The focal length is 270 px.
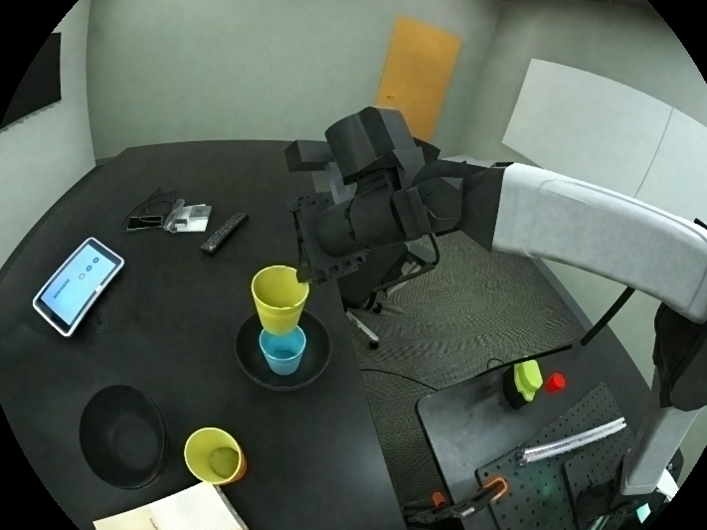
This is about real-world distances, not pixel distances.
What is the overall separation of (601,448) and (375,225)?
1.987ft

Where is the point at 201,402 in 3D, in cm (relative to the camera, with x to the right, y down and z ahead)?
(-27.1, 24.2, 37.8)

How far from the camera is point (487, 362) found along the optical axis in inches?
55.29

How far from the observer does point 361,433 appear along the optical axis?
1.316 ft

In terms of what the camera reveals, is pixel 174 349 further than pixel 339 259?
Yes

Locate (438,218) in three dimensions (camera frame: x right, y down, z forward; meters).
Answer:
(0.056, -0.031, 0.170)

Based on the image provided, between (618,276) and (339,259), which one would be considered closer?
(618,276)

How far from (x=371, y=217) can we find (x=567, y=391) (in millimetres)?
551

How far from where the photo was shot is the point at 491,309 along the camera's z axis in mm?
1772

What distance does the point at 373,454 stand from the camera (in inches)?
14.66

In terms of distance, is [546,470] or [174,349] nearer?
[546,470]

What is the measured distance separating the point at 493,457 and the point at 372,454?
0.199 metres

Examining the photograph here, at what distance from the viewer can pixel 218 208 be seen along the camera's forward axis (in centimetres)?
82.6

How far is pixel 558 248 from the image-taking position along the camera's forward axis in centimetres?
13.4

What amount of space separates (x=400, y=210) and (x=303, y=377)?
38.5cm

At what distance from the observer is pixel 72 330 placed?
1.126 ft

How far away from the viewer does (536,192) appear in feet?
0.419

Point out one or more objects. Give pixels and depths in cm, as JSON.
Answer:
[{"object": "remote control", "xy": [216, 245], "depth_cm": 65.9}, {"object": "yellow cup", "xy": [287, 297], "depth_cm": 40.7}, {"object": "black bowl", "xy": [126, 429], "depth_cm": 27.6}, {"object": "white tablet", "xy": [78, 298], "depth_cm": 38.8}]
